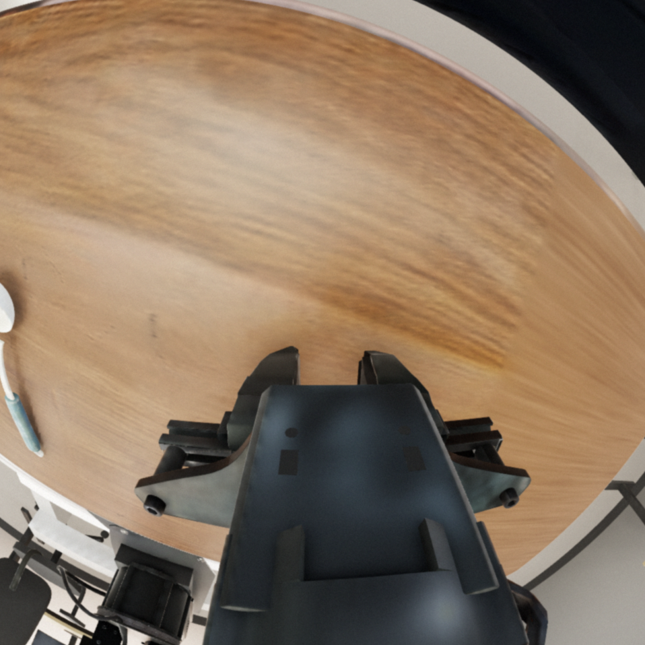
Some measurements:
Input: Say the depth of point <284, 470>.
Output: Point <284, 470> sits about 1.4 inches away.
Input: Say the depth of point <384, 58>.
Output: Point <384, 58> sits about 4.0 inches away.
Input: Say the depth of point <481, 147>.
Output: Point <481, 147> sits about 4.6 inches away.
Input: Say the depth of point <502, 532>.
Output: Point <502, 532> sits about 8.9 inches away.
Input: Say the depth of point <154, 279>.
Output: Point <154, 279> sits about 5.2 inches away.
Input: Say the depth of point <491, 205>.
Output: Point <491, 205> sits about 4.9 inches away.
